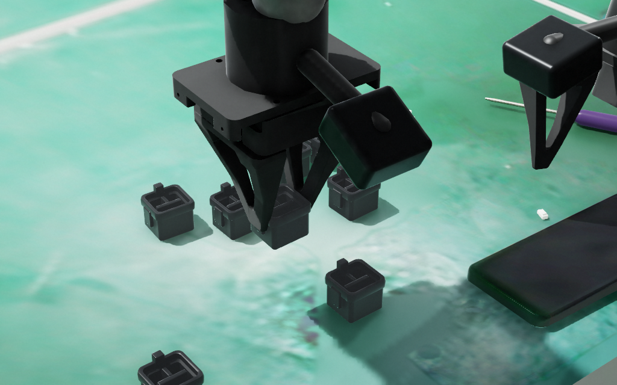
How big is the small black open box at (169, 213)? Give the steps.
Actual size ≈ 3.9 cm
Edges: (159, 182), (177, 235)
Apparent size = √((177 - 159)² + (235 - 182)²) = 56 px
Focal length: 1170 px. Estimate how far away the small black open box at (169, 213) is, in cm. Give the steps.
Distance = focal length × actual size / apparent size = 1170 × 3.9 / 56 = 81.5 cm
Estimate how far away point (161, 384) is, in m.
0.656
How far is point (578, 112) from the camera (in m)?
0.790
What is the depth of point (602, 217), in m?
0.806
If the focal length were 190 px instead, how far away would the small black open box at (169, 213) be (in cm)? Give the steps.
Distance = focal length × actual size / apparent size = 190 × 3.9 / 56 = 13.2 cm
